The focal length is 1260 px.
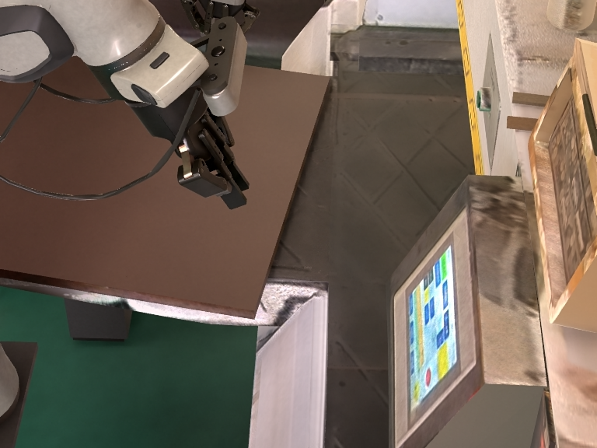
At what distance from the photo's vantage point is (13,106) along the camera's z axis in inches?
81.64

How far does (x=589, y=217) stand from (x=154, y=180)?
0.974 metres

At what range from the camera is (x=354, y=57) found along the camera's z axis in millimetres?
2206

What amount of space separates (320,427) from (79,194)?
546 mm

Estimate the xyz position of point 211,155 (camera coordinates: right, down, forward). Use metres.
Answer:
(-0.091, -0.071, 1.322)

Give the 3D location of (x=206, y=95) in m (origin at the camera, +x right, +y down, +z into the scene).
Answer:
(-0.088, -0.123, 1.208)

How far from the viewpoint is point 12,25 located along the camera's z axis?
1174mm

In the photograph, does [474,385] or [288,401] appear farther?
[288,401]

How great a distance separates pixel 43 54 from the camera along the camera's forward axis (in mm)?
1192

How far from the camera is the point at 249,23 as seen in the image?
2.141 meters

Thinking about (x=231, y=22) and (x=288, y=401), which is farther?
(x=288, y=401)

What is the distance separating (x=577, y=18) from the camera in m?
1.443

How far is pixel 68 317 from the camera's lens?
2.822 meters

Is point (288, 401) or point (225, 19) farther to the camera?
point (288, 401)

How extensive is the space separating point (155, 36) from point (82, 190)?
747 mm

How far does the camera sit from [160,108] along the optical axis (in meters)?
1.255

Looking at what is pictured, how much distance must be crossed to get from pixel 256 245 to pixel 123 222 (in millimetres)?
203
